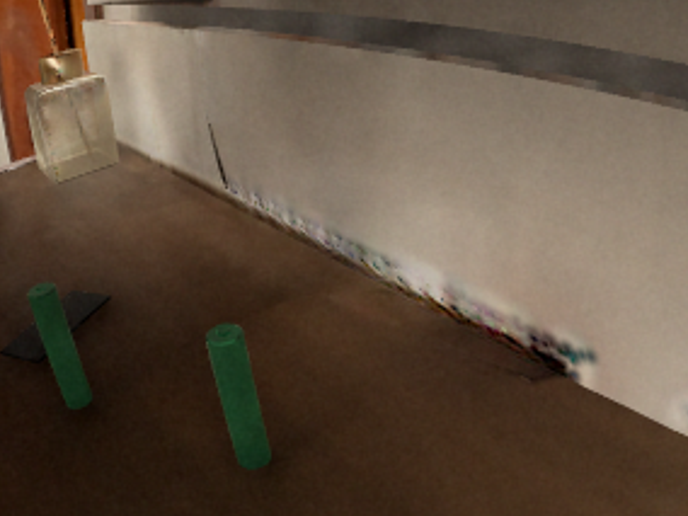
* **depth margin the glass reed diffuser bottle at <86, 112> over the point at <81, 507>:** 25.4 centimeters
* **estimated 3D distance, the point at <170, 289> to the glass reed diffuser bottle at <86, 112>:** 20.6 centimeters
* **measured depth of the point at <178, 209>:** 37.6 centimeters
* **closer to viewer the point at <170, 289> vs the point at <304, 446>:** the point at <304, 446>
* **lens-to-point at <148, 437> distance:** 20.6 centimeters
